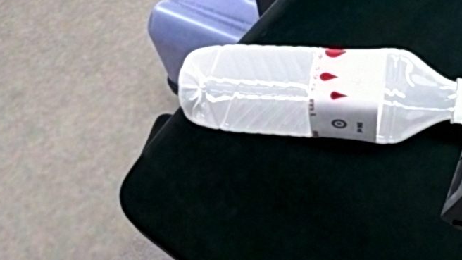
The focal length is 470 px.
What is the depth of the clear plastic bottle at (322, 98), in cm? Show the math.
Physical span ≈ 6.6 cm
Edge pixels: (321, 136), (324, 48)
Apparent span = √((324 − 321)² + (136 − 48)²) = 88 px
Distance = focal length × physical span ÷ apparent span = 470 × 6.6 ÷ 88 = 35.2 cm
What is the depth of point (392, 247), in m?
0.33
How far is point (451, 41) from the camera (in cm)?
41.1
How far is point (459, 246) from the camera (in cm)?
31.9
